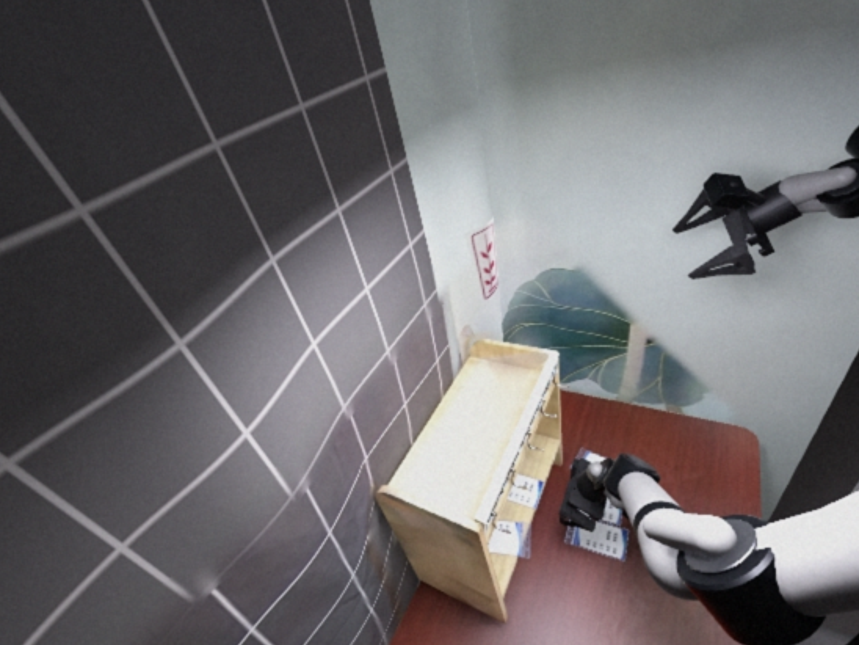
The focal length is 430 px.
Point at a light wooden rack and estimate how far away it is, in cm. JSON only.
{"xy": [521, 433], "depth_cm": 69.9}
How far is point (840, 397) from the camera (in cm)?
182.6
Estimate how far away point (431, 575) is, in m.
0.848
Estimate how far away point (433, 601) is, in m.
0.877
